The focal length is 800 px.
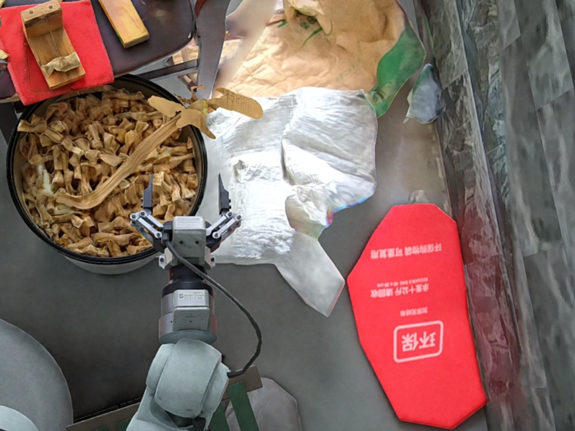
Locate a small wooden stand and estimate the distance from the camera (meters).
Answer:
[53, 37], 1.288 meters

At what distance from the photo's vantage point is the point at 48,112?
4.457 ft

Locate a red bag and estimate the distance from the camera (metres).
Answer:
(409, 367), 1.754 metres

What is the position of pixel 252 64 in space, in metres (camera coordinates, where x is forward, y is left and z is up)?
(1.824, 0.080, 0.344)

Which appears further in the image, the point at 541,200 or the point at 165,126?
the point at 541,200

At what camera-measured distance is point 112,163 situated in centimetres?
135.0

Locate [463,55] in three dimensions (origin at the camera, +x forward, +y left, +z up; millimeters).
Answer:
(1718, -380, 344)

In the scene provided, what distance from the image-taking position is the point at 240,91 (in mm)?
1812

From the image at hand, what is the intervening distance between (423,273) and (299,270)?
345mm

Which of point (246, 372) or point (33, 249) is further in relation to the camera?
point (33, 249)

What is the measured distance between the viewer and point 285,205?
1.535 metres

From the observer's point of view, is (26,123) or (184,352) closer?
(184,352)

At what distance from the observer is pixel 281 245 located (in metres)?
1.582

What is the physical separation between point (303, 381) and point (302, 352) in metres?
0.059

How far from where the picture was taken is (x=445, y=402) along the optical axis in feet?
5.734

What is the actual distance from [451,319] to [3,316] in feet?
3.127

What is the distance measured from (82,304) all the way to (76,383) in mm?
156

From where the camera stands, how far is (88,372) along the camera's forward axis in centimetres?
163.2

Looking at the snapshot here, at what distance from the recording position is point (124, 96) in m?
1.401
